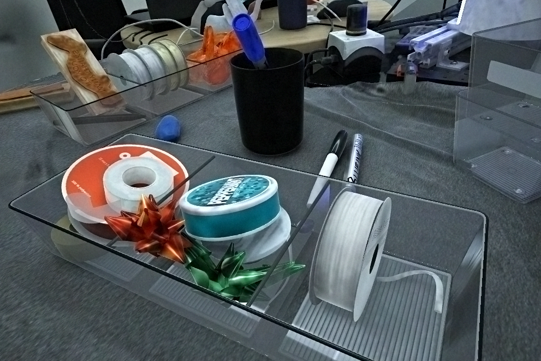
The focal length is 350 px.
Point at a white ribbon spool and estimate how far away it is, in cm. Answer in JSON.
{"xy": [361, 247], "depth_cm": 19.1}
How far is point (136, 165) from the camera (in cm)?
28.7
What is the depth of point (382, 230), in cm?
22.5
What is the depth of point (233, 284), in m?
0.222
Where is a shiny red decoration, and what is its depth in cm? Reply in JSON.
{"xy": [151, 236], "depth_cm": 22.3}
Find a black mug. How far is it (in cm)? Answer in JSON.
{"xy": [272, 102], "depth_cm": 36.7}
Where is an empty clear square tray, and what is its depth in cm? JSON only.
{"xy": [527, 147], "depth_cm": 28.3}
